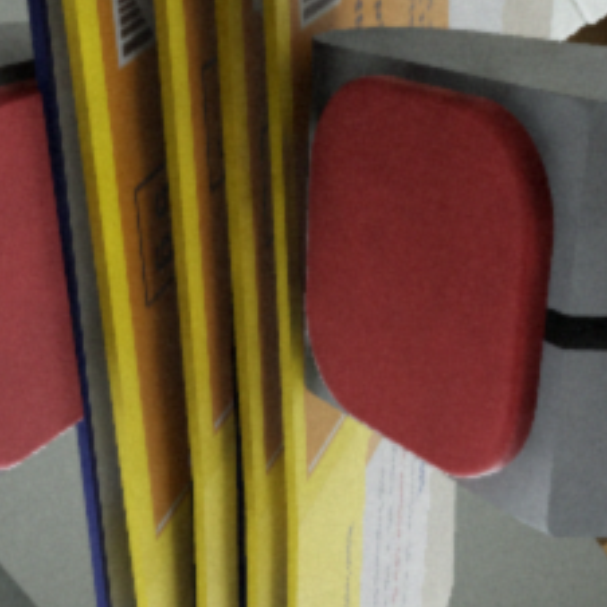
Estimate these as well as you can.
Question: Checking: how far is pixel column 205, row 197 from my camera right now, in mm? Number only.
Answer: 123

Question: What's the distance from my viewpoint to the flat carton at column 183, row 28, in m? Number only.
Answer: 0.115

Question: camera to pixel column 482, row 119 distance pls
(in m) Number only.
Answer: 0.103

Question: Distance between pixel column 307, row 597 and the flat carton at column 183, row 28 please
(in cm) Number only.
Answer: 6.5

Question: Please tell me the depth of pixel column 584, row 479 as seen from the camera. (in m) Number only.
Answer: 0.105

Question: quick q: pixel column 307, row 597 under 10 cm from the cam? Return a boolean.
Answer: false

